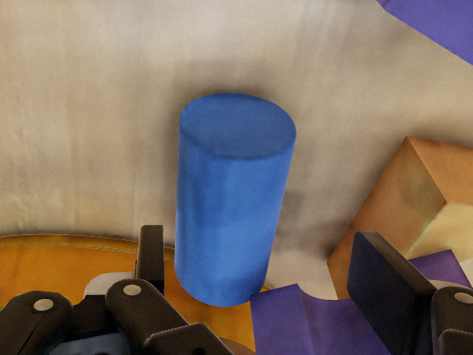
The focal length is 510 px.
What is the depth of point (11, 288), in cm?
21.3
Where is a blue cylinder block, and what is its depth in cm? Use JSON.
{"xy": [223, 131], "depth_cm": 16.7}
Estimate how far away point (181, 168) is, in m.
0.176
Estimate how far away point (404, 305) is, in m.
0.127
